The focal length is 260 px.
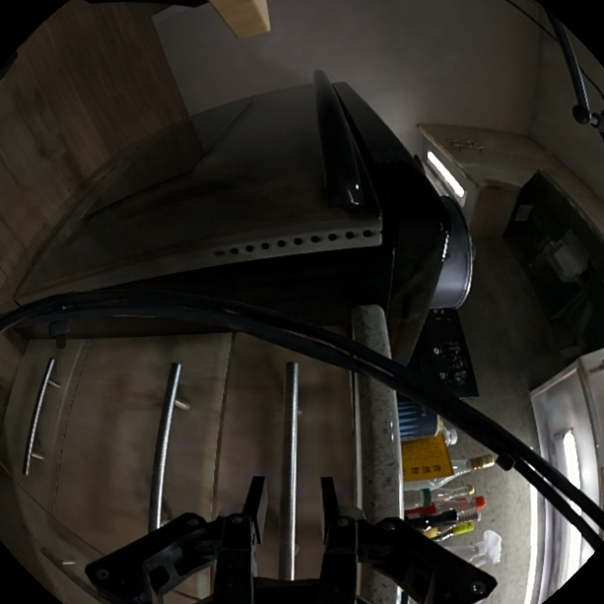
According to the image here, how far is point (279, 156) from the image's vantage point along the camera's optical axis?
25.7 centimetres

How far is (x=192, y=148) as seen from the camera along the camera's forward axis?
0.359 m

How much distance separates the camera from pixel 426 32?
810mm

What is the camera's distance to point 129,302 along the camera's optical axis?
26.1 centimetres

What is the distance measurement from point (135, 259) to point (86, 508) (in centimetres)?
32.5

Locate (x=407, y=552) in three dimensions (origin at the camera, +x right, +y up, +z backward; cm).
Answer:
(3.9, -9.1, -6.0)

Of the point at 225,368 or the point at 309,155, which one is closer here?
the point at 309,155

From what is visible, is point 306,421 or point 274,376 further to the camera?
point 274,376

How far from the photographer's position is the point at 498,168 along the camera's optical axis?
0.902m

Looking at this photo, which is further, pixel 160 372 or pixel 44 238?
pixel 44 238

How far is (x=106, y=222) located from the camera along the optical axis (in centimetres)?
28.0

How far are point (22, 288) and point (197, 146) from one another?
1.319 feet

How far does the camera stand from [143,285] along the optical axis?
9.26 inches

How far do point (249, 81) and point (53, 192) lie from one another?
1251 mm

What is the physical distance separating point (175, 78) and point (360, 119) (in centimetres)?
160.2

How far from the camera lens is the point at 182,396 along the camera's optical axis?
26.1cm

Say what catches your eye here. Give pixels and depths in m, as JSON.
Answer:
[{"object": "cabinet", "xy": [471, 162], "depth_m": 0.956}, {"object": "drawer", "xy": [44, 367], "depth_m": 0.330}, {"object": "oven door", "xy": [226, 176], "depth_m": 0.252}]

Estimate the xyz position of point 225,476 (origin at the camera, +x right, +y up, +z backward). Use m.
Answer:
(-0.073, -0.165, -0.205)
